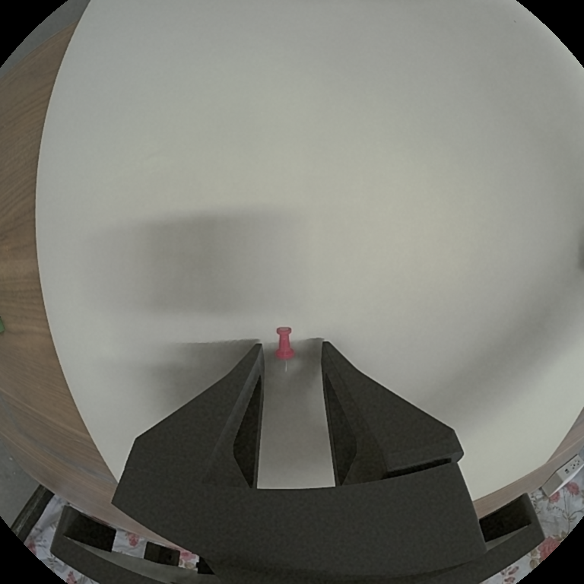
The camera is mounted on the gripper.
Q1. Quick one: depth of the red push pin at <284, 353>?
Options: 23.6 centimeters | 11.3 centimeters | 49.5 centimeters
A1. 11.3 centimeters

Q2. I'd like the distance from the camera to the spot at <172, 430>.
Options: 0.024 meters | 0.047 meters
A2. 0.047 meters

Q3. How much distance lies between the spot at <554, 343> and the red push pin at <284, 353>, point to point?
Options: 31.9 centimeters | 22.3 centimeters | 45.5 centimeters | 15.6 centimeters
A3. 22.3 centimeters

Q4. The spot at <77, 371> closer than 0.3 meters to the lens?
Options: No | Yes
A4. Yes

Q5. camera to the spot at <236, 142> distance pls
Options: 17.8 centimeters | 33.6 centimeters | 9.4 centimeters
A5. 9.4 centimeters

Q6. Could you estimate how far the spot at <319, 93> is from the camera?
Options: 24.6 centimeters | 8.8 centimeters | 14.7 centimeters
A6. 8.8 centimeters

